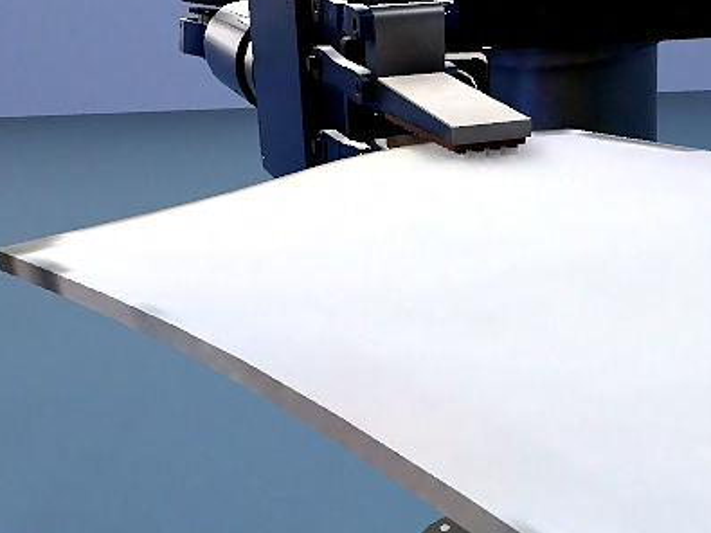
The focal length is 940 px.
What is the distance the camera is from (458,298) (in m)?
0.143

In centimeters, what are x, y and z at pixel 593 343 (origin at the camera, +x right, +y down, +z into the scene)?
(3.2, 1.0, 12.4)

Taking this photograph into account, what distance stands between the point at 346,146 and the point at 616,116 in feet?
1.359

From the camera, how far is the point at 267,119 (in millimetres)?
397

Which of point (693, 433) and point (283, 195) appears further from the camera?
point (283, 195)

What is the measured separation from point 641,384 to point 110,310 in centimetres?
8.6

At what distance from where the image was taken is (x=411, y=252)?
16.6 cm

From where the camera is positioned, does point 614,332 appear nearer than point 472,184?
Yes

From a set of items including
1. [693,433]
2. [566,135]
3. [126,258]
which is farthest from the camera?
[566,135]

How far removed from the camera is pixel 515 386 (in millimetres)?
113

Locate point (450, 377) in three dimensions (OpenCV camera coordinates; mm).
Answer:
(12, 14, 117)

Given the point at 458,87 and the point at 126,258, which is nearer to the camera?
the point at 126,258

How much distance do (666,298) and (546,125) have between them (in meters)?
0.550

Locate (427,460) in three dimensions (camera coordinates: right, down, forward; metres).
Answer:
(0.008, 0.021, 0.100)

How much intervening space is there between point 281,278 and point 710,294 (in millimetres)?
68

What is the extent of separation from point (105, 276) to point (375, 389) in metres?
0.066

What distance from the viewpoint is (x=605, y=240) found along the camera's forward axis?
169 millimetres

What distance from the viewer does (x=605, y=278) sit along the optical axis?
149 millimetres

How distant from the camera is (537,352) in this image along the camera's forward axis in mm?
122

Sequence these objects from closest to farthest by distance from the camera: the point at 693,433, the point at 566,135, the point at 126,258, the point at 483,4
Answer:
the point at 693,433 < the point at 126,258 < the point at 566,135 < the point at 483,4

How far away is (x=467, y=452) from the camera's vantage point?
10.0cm

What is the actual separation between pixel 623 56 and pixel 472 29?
109 mm

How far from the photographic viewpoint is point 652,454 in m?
0.097
